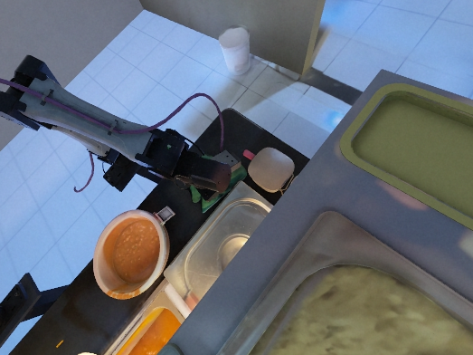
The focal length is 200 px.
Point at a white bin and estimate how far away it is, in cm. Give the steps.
Position in the image: (231, 43)
Opposite edges: (222, 49), (249, 49)
Size in the image = 249 − 222 = 27 px
Actual size ≈ 21.6 cm
Distance from the camera = focal length × actual size ÷ size in the image = 200 × 21.6 ÷ 27 = 160.0 cm
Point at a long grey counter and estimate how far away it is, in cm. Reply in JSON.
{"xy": [273, 243], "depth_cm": 16.4}
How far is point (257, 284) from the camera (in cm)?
15.7
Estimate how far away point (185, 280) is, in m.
0.53
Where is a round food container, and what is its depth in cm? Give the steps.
Position in the image: (137, 258)
Opposite edges: (95, 245), (168, 256)
Size in the image = √((168 − 95)² + (256 − 245)²) = 74 px
Actual size ≈ 21.9 cm
Distance from the camera = focal length × actual size ÷ size in the image = 200 × 21.9 ÷ 74 = 59.2 cm
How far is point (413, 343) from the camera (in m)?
0.13
